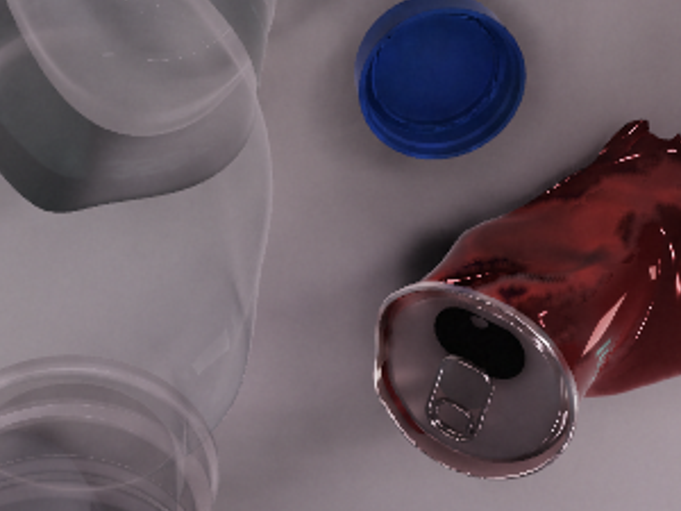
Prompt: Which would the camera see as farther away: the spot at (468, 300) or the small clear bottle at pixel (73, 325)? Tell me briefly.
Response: The spot at (468, 300) is farther.

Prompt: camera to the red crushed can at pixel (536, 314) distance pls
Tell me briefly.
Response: 26.9 cm, roughly.

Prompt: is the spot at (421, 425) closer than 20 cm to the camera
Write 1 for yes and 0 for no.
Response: 0

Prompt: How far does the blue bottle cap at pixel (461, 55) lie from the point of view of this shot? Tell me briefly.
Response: Roughly 28.2 cm from the viewpoint.

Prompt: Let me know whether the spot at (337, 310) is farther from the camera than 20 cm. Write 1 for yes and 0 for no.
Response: 1

